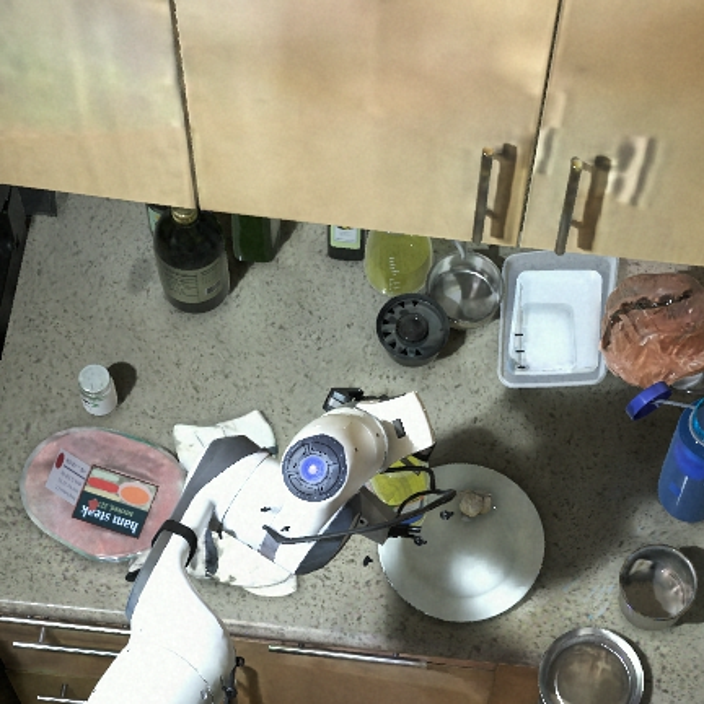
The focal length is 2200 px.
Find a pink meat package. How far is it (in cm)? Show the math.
Location: (113, 471)
Edges: (66, 545), (128, 434)
Size in pixels = sqrt((128 - 66)^2 + (545 - 434)^2) = 127 px
Actual size: about 17.1 cm
Distance from the camera = focal length * actual size / size in pixels = 2200 * 17.1 / 127 = 296.2 cm
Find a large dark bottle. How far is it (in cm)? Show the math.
Location: (181, 271)
Edges: (156, 264), (226, 255)
Size in pixels = sqrt((226 - 156)^2 + (264 - 255)^2) = 71 px
Actual size: about 9.2 cm
Distance from the camera = focal length * actual size / size in pixels = 2200 * 9.2 / 71 = 285.1 cm
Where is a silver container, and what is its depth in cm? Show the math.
Location: (664, 584)
Edges: (658, 544), (658, 630)
Size in pixels = 630 - 544 = 86 px
Actual size: about 11.6 cm
Distance from the camera = focal length * actual size / size in pixels = 2200 * 11.6 / 86 = 296.7 cm
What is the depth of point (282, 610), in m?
2.904
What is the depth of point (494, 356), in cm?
308.5
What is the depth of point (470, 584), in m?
2.943
